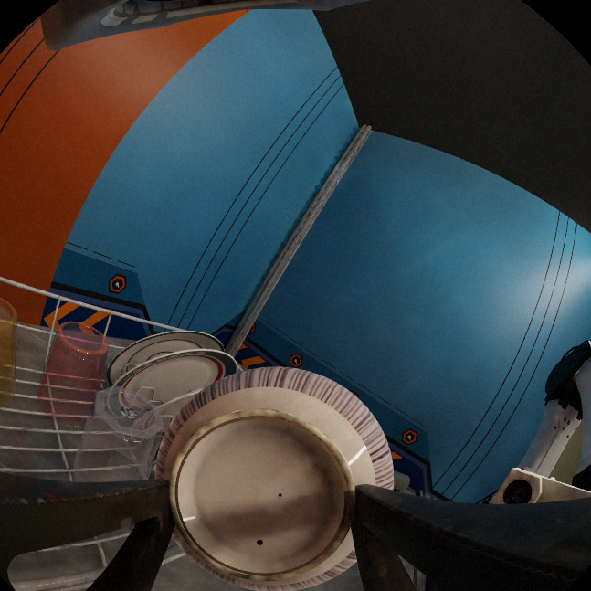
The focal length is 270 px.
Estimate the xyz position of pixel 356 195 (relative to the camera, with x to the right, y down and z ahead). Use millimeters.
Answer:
(199, -326, 823)

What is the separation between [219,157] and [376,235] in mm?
489

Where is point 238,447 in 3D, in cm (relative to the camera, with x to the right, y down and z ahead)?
(-1.6, 4.3, 6.7)

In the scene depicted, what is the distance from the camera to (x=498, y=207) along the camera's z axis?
24.79 inches

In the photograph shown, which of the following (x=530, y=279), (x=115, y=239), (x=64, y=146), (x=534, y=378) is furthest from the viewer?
(x=530, y=279)

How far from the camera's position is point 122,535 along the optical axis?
122 millimetres

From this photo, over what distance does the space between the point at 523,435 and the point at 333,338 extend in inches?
24.80

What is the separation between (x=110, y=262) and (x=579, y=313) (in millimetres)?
1178

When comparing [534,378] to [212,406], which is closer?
[212,406]

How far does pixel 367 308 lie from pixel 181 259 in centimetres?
50.1

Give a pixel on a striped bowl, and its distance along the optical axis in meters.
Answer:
(289, 487), 0.061 meters

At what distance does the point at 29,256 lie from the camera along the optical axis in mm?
286

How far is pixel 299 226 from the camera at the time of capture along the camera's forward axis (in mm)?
841

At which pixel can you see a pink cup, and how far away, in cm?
[58,392], 18.1 cm

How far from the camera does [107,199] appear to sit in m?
0.373

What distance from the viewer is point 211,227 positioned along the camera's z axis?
60.8 cm

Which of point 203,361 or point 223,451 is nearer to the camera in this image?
point 223,451

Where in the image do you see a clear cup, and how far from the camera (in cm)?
(130, 416), 17.1 cm

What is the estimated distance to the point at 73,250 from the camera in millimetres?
357

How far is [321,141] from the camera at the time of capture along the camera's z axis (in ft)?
2.504
